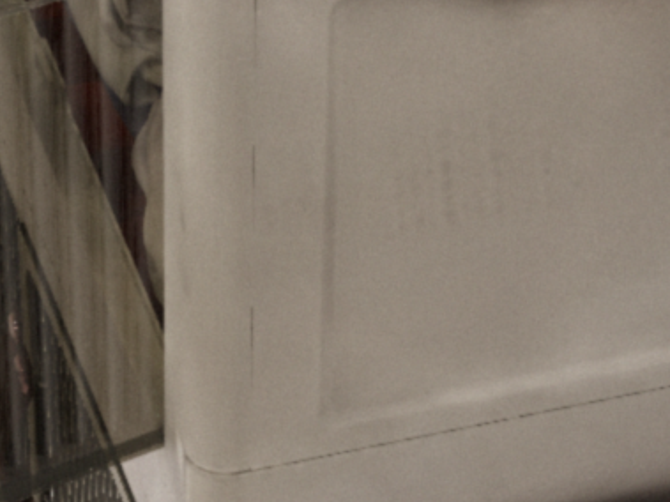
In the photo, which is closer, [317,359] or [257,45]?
[257,45]

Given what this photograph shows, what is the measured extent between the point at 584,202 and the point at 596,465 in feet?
0.376

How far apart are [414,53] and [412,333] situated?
11.3 centimetres

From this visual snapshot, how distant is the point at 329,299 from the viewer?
1318mm

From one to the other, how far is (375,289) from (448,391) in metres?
0.056

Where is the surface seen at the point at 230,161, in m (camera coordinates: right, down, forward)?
(-0.031, -0.027, 1.268)

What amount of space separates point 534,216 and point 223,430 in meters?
0.120

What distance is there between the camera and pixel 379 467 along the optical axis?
1.370 m

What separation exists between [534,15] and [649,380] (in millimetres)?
165

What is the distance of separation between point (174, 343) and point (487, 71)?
0.473 ft

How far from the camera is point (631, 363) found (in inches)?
54.18

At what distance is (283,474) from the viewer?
1359 millimetres

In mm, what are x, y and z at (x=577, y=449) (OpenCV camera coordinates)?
(80, 66, 1393)

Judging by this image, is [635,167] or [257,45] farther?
[635,167]

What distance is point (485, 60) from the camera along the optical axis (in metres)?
1.276

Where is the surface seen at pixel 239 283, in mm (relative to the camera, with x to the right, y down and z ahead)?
(-29, 10, 1300)

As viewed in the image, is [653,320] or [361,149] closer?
[361,149]

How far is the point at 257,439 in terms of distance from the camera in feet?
4.413

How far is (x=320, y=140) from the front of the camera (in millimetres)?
1273

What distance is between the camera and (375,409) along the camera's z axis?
1.355m

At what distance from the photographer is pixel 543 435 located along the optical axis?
54.48 inches
